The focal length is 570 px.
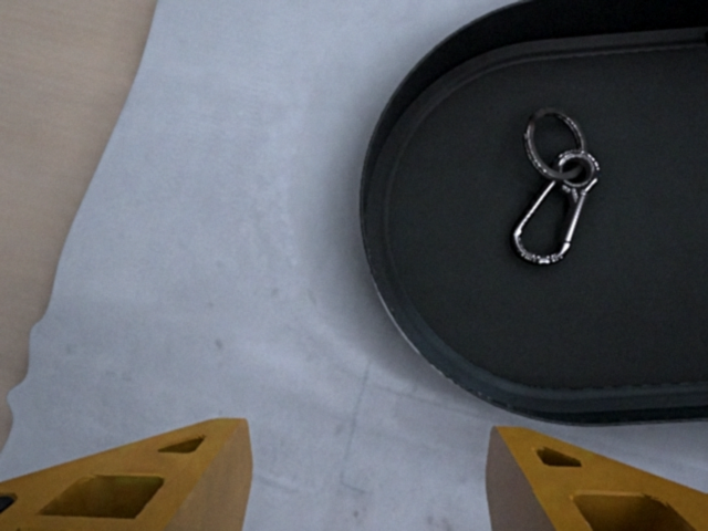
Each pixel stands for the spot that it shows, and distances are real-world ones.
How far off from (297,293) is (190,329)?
4.5 centimetres

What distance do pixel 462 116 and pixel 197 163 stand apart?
112mm

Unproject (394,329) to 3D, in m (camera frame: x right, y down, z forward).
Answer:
(0.016, 0.025, 0.226)

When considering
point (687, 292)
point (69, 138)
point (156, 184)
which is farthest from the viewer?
point (69, 138)

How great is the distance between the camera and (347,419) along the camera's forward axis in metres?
0.223

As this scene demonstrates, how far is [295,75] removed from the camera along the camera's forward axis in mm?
242

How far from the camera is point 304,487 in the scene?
8.69 inches

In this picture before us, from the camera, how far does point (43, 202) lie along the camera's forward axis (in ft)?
0.860

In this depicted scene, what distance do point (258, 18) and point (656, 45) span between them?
16.6cm

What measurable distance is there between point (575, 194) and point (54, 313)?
21.5 centimetres

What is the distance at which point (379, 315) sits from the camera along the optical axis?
227 mm

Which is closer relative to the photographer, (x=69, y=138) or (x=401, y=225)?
(x=401, y=225)

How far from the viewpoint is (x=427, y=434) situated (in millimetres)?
221

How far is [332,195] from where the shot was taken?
0.770 ft

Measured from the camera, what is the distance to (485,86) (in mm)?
233

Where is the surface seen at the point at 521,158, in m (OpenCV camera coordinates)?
(0.067, -0.043, 0.228)

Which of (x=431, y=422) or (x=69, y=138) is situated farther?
(x=69, y=138)
